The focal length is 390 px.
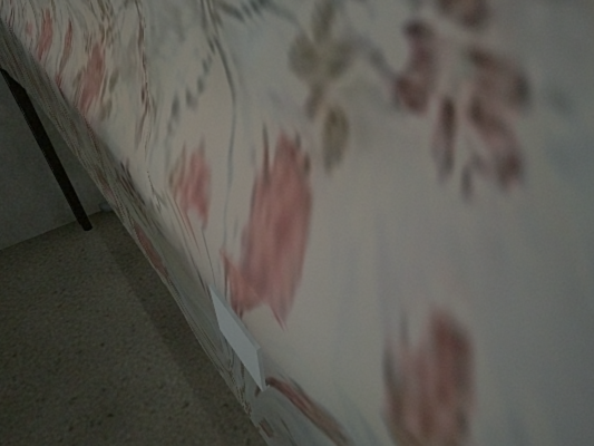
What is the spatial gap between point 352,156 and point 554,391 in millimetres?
112

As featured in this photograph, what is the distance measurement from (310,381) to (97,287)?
1.38 metres

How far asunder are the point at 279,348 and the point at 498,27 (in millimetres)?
175

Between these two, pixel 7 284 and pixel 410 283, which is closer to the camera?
pixel 410 283

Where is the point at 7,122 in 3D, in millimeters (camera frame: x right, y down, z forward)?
(-964, -335, 1307)

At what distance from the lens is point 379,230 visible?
0.539 ft

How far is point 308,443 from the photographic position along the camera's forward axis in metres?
0.25

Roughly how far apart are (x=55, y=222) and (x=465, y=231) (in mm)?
1776

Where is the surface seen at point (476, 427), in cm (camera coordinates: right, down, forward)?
(6.5, 7.4, 14.3)

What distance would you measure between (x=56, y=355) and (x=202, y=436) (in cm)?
53.3

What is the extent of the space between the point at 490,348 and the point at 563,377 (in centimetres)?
2.2

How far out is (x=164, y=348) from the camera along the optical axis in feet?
3.92

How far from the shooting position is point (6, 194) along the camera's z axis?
142.1 centimetres

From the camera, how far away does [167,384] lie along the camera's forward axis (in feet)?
3.65

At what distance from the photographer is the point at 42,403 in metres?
1.08

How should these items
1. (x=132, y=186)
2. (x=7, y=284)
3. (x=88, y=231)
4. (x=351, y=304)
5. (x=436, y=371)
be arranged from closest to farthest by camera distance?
1. (x=436, y=371)
2. (x=351, y=304)
3. (x=132, y=186)
4. (x=7, y=284)
5. (x=88, y=231)

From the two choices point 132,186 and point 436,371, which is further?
point 132,186

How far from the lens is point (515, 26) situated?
0.398ft

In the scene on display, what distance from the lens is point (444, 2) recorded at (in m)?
0.13

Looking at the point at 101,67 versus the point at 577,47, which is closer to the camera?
the point at 577,47

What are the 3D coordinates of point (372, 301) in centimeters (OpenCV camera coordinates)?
(3.1, 3.2, 16.2)

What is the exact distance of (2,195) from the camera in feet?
4.65

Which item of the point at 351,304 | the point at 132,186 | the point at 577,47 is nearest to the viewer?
the point at 577,47
